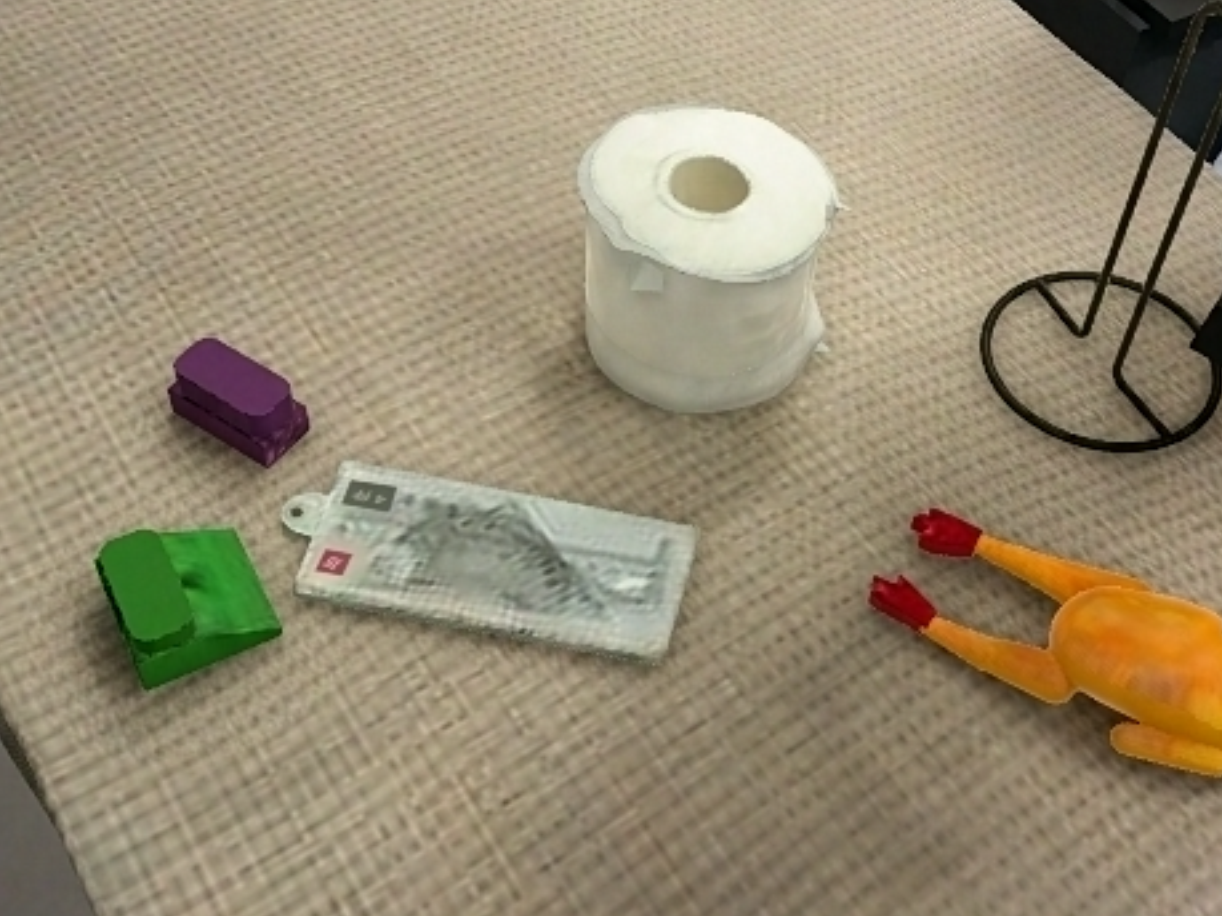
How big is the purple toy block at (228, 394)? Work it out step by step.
Real size ≈ 7.1 cm
Endpoints: (175, 362), (300, 438)
Apparent size = √((300 − 175)² + (438 − 362)²) = 146 px
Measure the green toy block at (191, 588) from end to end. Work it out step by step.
Real size ≈ 6.7 cm
Endpoints: (117, 620), (252, 564)
Apparent size = √((252 − 117)² + (620 − 564)²) = 146 px
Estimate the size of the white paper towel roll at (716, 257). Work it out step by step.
Real size ≈ 15.9 cm
Endpoints: (706, 104), (726, 409)
Apparent size = √((726 − 706)² + (409 − 104)²) = 306 px
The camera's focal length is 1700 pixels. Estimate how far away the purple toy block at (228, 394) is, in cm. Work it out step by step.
Distance from the camera = focal length × real size / apparent size = 1700 × 7.1 / 146 = 82.7 cm
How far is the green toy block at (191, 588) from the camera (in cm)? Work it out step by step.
Distance from the camera = focal length × real size / apparent size = 1700 × 6.7 / 146 = 78.0 cm
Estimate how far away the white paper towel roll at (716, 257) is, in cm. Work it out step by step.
Distance from the camera = focal length × real size / apparent size = 1700 × 15.9 / 306 = 88.3 cm
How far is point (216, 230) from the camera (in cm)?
95.3
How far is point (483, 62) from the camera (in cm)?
106.1
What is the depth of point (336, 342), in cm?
90.1
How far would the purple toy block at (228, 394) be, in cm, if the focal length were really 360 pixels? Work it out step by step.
Distance from the camera = focal length × real size / apparent size = 360 × 7.1 / 146 = 17.5 cm
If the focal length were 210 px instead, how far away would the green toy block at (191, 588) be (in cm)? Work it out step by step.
Distance from the camera = focal length × real size / apparent size = 210 × 6.7 / 146 = 9.6 cm
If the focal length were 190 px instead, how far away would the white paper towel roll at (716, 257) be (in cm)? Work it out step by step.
Distance from the camera = focal length × real size / apparent size = 190 × 15.9 / 306 = 9.9 cm
